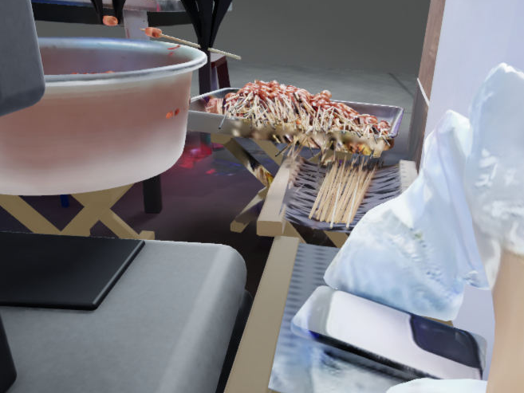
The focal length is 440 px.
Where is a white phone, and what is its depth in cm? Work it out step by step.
Pixel: (380, 332)
Edge pixels: (301, 307), (484, 367)
Size in the image = sqrt((484 - 301)**2 + (367 - 307)**2) = 193 px
Actual size ~ 17.0 cm
Depth = focal length * actual size / size in the image = 440 * 17.0 / 193 = 38.8 cm
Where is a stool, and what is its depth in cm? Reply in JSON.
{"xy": [250, 211], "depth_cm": 104.6}
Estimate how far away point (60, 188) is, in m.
0.642
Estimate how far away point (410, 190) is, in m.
0.473
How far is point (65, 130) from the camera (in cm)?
60.0
